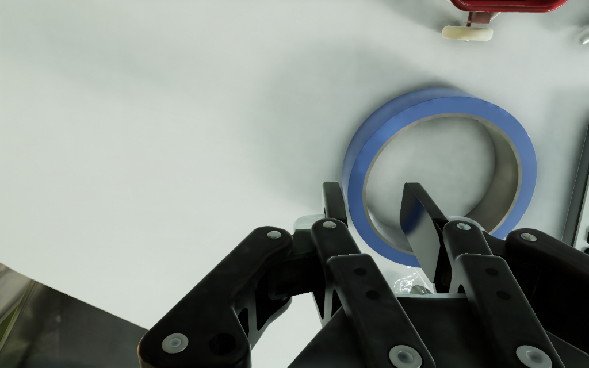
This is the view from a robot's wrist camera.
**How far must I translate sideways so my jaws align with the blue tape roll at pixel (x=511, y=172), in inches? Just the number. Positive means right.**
3.1

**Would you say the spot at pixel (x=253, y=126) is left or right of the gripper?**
left

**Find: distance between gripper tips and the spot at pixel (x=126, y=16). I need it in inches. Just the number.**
5.6

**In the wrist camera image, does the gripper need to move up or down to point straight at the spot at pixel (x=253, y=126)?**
up

